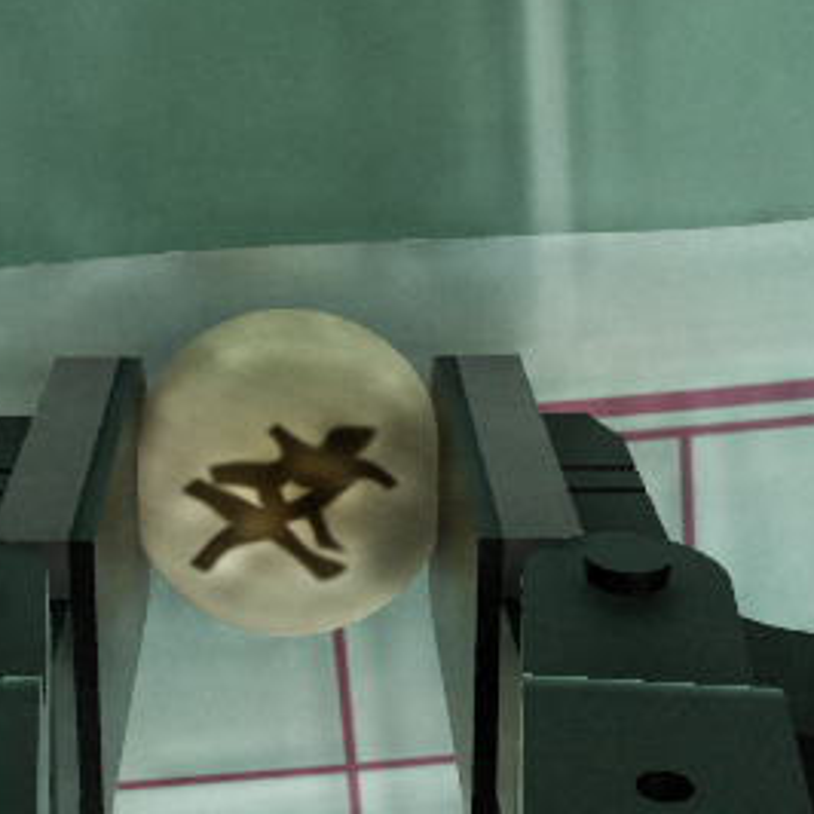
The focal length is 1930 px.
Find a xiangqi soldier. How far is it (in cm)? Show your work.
Position in the image: (310, 402)
Endpoints: (287, 309), (287, 635)
Span in the image = 635 - 309 = 326 px
Actual span ≈ 2.6 cm
Depth = focal length × actual span / span in the image = 1930 × 2.6 / 326 = 15.4 cm
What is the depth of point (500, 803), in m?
0.123
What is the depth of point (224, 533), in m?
0.150
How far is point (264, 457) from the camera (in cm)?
14.8
